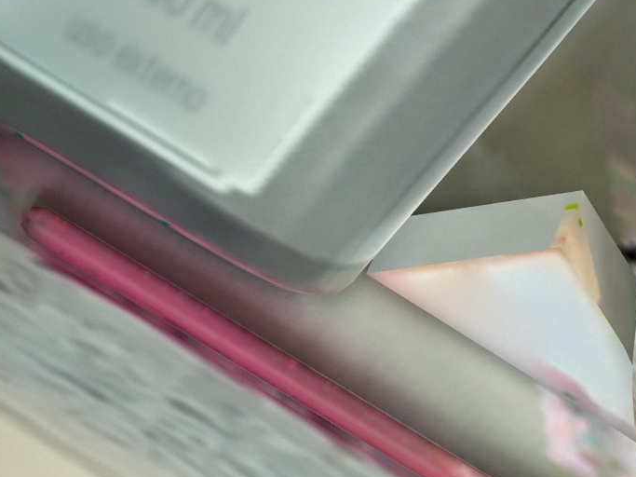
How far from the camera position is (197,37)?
0.416m

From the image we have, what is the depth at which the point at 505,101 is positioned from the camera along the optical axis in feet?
1.355

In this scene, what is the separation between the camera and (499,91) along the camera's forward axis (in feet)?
1.342

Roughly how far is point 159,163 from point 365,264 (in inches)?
1.52

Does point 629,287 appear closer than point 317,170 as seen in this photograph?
No

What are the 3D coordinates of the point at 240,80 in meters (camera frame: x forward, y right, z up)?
(0.419, -0.012, 0.024)

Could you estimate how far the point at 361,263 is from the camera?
446mm

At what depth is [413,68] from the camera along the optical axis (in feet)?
1.333

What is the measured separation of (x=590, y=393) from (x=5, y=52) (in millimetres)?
117

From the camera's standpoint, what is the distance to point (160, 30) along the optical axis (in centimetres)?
41.7

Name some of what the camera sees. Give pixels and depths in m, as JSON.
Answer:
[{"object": "thin pink rod", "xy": [258, 349], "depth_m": 0.440}]

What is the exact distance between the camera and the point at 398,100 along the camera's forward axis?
1.350 feet

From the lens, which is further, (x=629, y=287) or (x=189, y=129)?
(x=629, y=287)

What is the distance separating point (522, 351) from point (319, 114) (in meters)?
0.070

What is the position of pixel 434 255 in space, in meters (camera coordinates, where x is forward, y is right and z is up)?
(0.460, 0.020, -0.003)

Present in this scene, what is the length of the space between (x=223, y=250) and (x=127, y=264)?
0.057 ft

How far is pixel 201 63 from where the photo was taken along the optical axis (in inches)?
16.51

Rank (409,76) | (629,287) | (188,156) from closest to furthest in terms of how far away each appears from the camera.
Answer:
(409,76), (188,156), (629,287)
